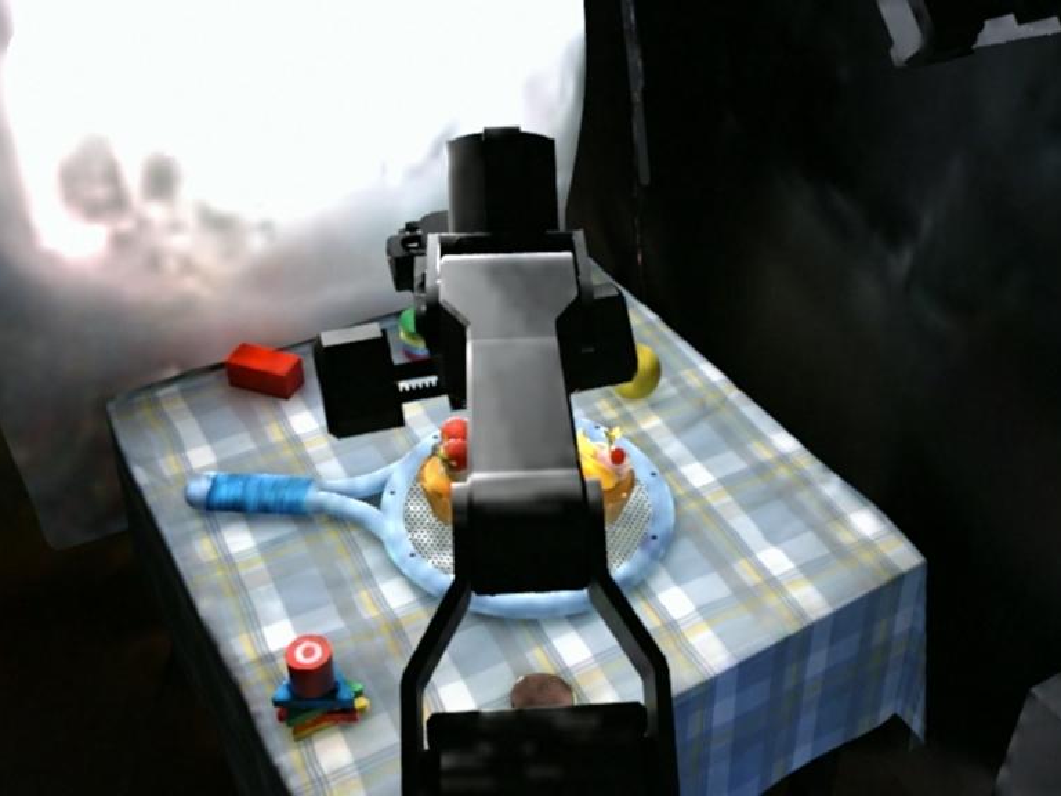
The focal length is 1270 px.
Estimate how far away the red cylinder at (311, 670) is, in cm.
79.9
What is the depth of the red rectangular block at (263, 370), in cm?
108.4
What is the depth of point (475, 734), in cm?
37.8
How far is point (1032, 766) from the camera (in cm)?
90.7
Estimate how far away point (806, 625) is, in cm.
92.2
